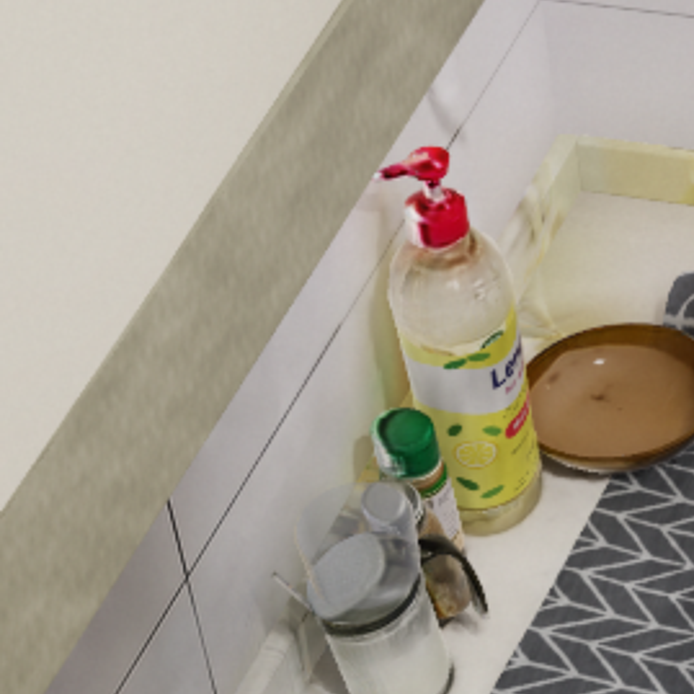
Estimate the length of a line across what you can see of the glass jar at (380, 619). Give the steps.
Actual size ≈ 6.5 cm
Edges: (333, 649), (425, 591)
Size in pixels = sqrt((425 - 333)^2 + (649 - 591)^2) = 109 px
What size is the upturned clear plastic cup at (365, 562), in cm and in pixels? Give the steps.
Actual size ≈ 7.9 cm
Edges: (340, 485), (380, 605)
Size in pixels = sqrt((380 - 340)^2 + (605 - 485)^2) = 126 px
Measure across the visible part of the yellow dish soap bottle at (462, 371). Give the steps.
Actual size ≈ 7.3 cm
Edges: (410, 384), (523, 357)
Size in pixels = sqrt((523 - 410)^2 + (384 - 357)^2) = 116 px
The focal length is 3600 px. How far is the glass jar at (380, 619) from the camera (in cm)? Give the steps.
Distance from the camera = focal length * actual size / size in pixels = 3600 * 6.5 / 109 = 214.7 cm
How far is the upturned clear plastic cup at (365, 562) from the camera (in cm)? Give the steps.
Distance from the camera = focal length * actual size / size in pixels = 3600 * 7.9 / 126 = 225.7 cm
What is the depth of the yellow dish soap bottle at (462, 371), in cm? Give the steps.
Distance from the camera = focal length * actual size / size in pixels = 3600 * 7.3 / 116 = 226.6 cm
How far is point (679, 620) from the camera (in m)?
2.219
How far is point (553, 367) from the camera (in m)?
2.380
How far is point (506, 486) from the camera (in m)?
2.273
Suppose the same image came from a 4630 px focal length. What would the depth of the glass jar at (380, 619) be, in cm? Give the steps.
Distance from the camera = focal length * actual size / size in pixels = 4630 * 6.5 / 109 = 276.1 cm
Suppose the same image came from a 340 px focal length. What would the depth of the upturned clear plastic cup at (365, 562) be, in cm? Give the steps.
Distance from the camera = focal length * actual size / size in pixels = 340 * 7.9 / 126 = 21.3 cm
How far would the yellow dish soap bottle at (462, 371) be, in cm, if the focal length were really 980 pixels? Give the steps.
Distance from the camera = focal length * actual size / size in pixels = 980 * 7.3 / 116 = 61.7 cm
